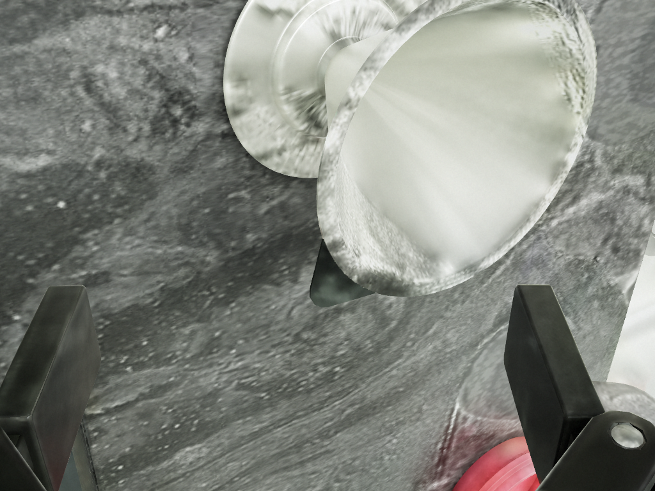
Q: Compute the depth difference, the surface at (579, 267) minus the surface at (342, 75). Round it.
A: 0.22 meters.
Q: Checking: how far is the surface at (636, 371) from my camera right now? Round it.
A: 0.77 meters.
Q: Which is further off, the surface at (362, 420) or the surface at (442, 208)?
A: The surface at (362, 420).
Q: Give the depth of the surface at (603, 98) relative to the camera. Round it.
A: 0.41 meters.
Q: How far back from the lens is the surface at (456, 13)? Round it.
A: 0.24 meters.
Q: Not the pixel distance, the real one: how far is the surface at (362, 420) from the surface at (579, 267)? Round it.
A: 0.16 meters.
